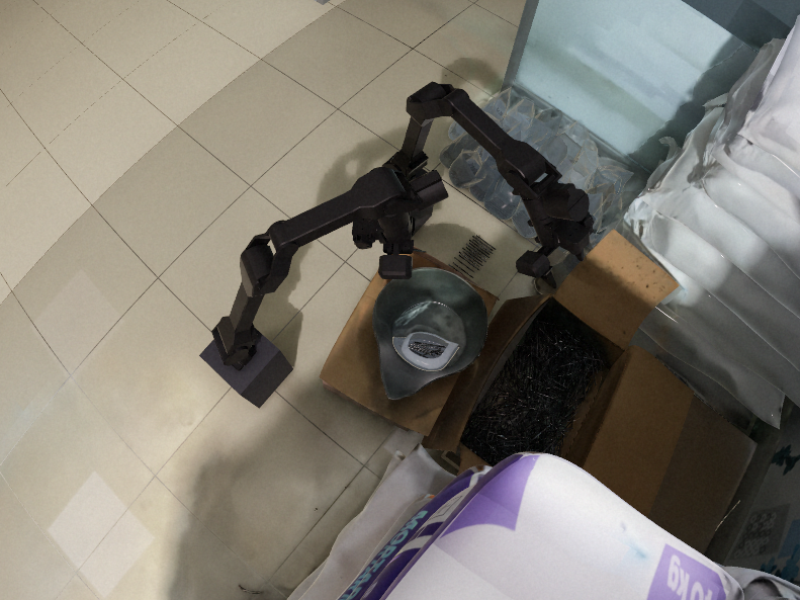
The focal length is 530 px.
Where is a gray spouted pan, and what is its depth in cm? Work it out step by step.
Location: (428, 300)
Edge pixels: (378, 348), (482, 298)
Span in the image = √((482 - 378)² + (348 - 298)²) = 115 px
Physical span ≈ 25.1 cm
Distance from the camera = focal length × physical span / span in the image = 530 × 25.1 / 115 = 115.7 cm
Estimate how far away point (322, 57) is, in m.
1.800
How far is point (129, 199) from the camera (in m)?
1.479
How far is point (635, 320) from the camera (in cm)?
122.8
